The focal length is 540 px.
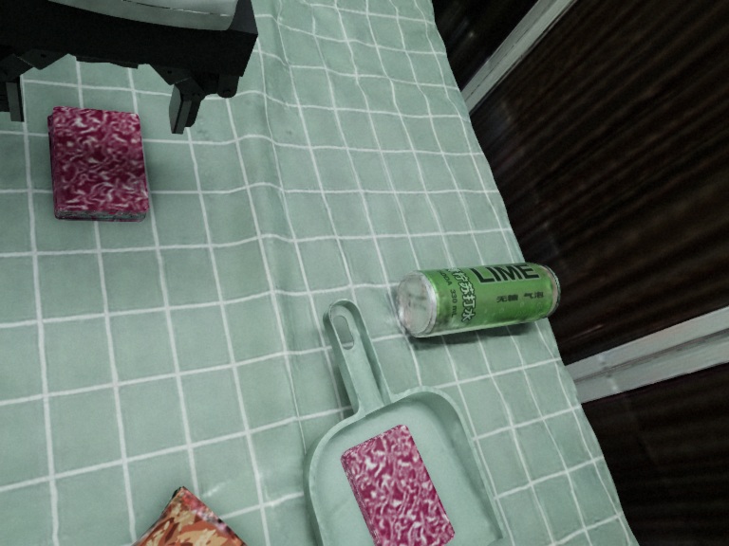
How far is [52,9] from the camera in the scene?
188mm

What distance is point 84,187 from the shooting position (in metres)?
0.380

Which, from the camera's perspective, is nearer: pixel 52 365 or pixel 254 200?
pixel 52 365

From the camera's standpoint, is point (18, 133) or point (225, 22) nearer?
point (225, 22)

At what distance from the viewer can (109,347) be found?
35.3 centimetres

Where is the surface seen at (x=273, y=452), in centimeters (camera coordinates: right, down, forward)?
(-6.1, 12.1, 36.5)

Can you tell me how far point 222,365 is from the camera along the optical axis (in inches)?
15.01

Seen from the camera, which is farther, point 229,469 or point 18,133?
point 18,133

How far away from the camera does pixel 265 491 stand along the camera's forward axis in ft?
1.170

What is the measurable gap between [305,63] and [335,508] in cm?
41.0

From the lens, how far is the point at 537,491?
45.4cm

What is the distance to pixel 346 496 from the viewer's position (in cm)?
37.7

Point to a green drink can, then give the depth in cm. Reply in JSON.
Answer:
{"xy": [503, 301], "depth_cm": 45.4}

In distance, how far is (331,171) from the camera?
499 millimetres

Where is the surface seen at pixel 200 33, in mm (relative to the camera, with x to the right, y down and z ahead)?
(-64, -94, 212)

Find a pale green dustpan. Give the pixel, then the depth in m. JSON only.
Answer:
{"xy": [442, 425], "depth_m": 0.428}

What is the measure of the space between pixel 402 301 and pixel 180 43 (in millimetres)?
291

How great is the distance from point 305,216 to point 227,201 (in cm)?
6.7

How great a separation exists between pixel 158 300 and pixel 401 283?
0.629 ft

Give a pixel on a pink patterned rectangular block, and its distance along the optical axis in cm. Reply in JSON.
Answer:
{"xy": [369, 465], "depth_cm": 39.0}
